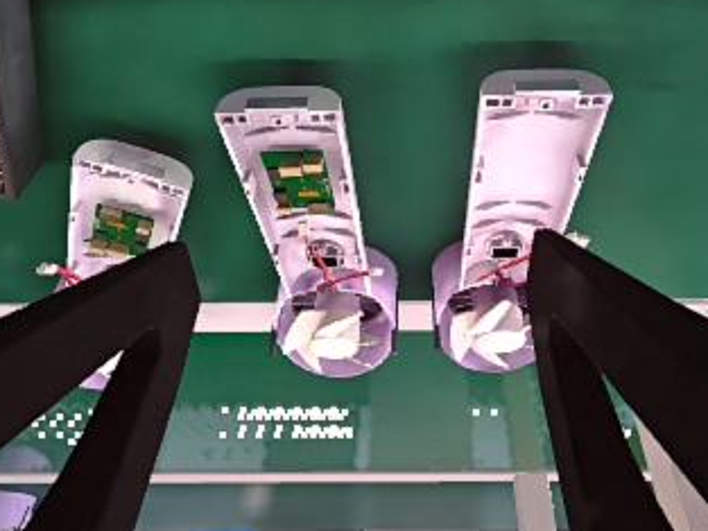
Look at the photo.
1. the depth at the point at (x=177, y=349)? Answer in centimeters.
9.2 cm
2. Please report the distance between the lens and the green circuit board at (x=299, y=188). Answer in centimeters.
20.2 cm
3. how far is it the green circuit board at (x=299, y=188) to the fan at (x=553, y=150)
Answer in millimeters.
99 mm
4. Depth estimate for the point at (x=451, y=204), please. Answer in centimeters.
23.8 cm
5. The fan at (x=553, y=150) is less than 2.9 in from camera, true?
no
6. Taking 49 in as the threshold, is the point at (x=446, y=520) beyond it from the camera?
no
